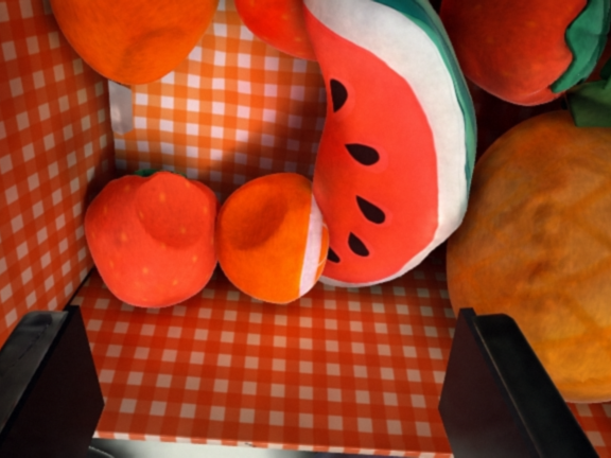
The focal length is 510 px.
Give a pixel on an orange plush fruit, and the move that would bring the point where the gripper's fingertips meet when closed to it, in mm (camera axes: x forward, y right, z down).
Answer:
(259, 228), offset (107, -12, -18)

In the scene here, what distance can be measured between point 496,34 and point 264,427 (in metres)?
0.149

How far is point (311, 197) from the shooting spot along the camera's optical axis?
0.188 metres

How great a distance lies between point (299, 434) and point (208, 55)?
0.145m

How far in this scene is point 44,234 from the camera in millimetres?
177

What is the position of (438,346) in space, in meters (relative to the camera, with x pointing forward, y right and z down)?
(0.211, 0.055, 0.048)

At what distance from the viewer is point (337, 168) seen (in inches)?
6.69

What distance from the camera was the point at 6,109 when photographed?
5.82 inches

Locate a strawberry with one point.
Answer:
[154, 254]

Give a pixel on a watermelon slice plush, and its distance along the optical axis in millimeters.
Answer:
(421, 126), 150 millimeters

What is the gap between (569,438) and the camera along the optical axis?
0.178ft

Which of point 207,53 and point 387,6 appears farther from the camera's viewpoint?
point 207,53

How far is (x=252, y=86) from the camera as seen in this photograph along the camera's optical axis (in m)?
0.203

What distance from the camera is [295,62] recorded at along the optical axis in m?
0.199

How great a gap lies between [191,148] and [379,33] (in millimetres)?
109

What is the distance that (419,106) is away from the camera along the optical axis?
145mm

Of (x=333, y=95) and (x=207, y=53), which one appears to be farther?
(x=207, y=53)

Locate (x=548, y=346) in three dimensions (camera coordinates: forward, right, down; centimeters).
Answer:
(15.9, 7.4, 3.6)

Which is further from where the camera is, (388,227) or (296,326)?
(296,326)

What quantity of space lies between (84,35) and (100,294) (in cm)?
10.5
